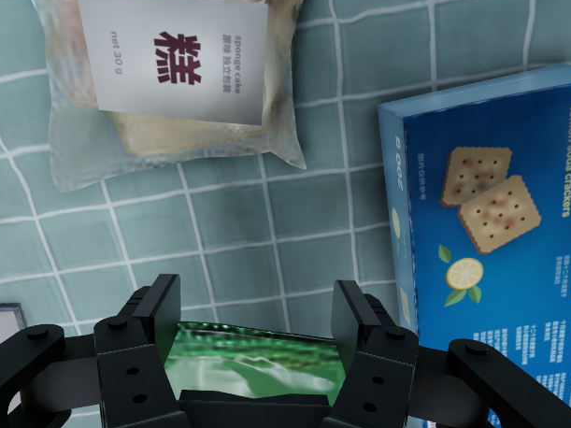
The range from the camera to pixel (109, 346) is 10 centimetres.
Pixel (26, 355) appears at a camera distance of 9 centimetres.
Pixel (210, 183) has a depth from the camera of 24 centimetres.
Between pixel (317, 203) and pixel (432, 171), the more distant from the lens is pixel (317, 203).
Measured in 3D, the distance from pixel (168, 102) to pixel (432, 171) is 12 centimetres.
For pixel (293, 146) versus pixel (168, 102), closer to the camera is pixel (168, 102).
